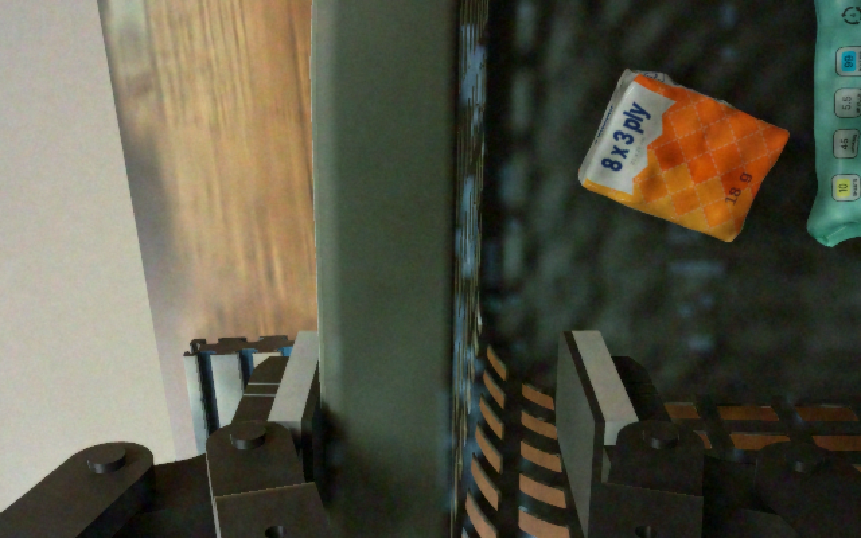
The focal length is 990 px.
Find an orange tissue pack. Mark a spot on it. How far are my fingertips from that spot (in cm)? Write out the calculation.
Where the fingertips would meet: at (449, 389), depth: about 18.1 cm
Orange tissue pack: at (685, 166), depth: about 41.5 cm
Ahead = object depth - fingertip depth = 41.5 - 18.1 = 23.4 cm
Right of the fingertips: about 10.4 cm
Down from the fingertips: about -6.5 cm
Straight-line distance = sqrt(ahead^2 + right^2 + down^2) = sqrt(23.4^2 + 10.4^2 + (-6.5)^2) = 26.4 cm
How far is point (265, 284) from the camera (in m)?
0.493
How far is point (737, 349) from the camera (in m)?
0.473
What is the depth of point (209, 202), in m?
0.479
